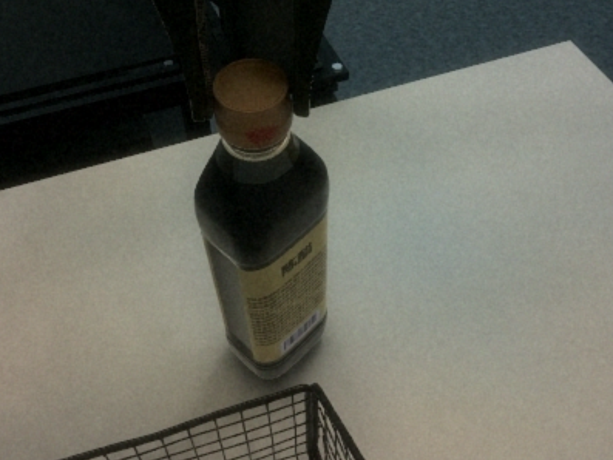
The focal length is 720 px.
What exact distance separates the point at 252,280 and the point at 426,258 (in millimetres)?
215

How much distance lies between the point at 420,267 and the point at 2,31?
51.4cm

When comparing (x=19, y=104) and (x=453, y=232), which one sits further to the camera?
(x=19, y=104)

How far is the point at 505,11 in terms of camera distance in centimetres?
203.1

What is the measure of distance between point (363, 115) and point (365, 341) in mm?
234

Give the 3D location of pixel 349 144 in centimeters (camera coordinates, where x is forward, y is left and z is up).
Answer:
(62.2, -3.8, 7.4)

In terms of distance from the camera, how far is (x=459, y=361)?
48.7cm

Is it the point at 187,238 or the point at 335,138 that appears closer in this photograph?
the point at 187,238

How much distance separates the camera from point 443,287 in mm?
526

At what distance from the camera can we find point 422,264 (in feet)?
1.77

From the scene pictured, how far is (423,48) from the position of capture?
6.314 ft

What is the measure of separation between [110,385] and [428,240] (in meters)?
0.26

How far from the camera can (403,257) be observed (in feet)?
1.78

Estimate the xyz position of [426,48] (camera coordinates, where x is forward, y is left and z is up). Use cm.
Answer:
(192.4, -32.5, 48.9)

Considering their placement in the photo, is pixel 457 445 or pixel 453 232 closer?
pixel 457 445

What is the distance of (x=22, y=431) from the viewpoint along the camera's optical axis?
1.505 feet

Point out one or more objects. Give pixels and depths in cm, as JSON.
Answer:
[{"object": "dark vinegar bottle", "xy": [254, 229], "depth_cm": 33.0}]

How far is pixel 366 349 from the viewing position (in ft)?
1.62
